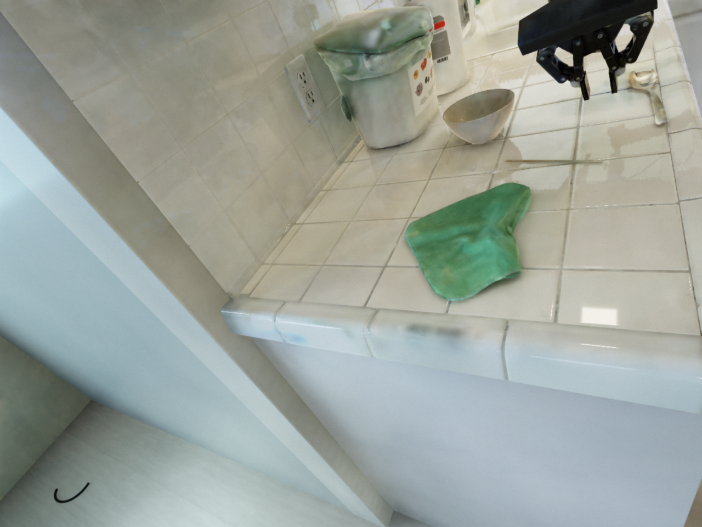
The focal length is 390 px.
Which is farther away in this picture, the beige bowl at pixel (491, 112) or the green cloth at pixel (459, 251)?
beige bowl
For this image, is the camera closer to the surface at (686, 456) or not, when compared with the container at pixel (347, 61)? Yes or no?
yes
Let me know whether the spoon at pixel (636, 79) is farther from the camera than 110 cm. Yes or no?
no
